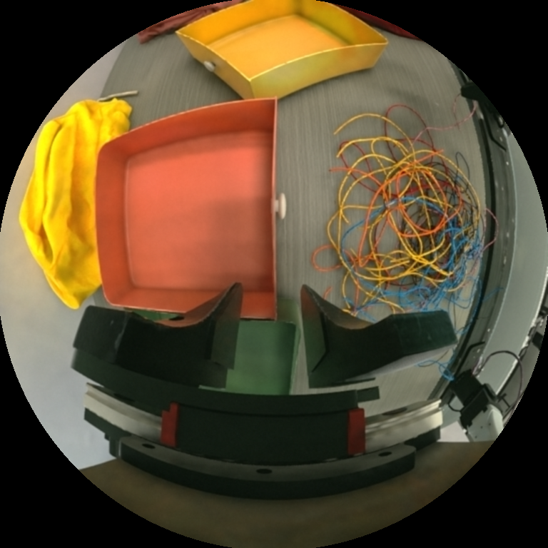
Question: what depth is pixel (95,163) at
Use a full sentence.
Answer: The camera depth at pixel (95,163) is 0.140m.

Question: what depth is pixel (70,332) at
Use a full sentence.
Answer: The camera depth at pixel (70,332) is 0.190m.

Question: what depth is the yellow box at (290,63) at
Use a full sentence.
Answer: The camera depth at the yellow box at (290,63) is 0.095m.

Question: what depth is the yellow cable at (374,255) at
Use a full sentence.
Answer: The camera depth at the yellow cable at (374,255) is 0.195m.

